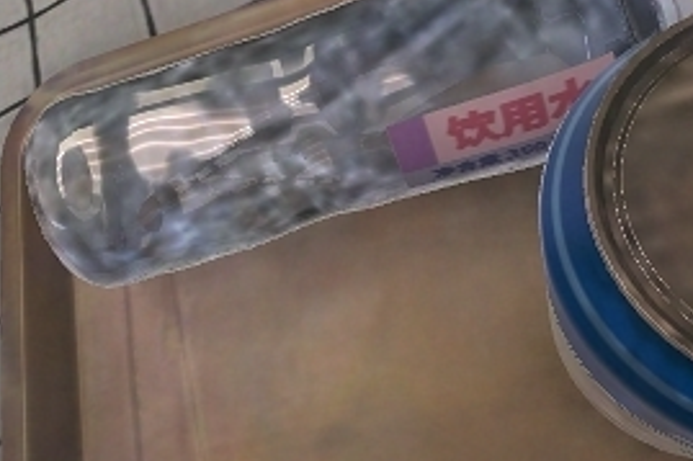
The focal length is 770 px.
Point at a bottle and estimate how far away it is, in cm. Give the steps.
Pixel: (513, 9)
Edges: (39, 224), (659, 2)
Size in pixels = √((659 − 39)² + (224 − 2)²) = 659 px
True size ≈ 15.9 cm
Distance from the camera = focal length × true size ÷ size in pixels = 770 × 15.9 ÷ 659 = 18.6 cm
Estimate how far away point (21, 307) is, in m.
0.233
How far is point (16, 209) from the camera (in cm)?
24.7
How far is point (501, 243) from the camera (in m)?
0.209
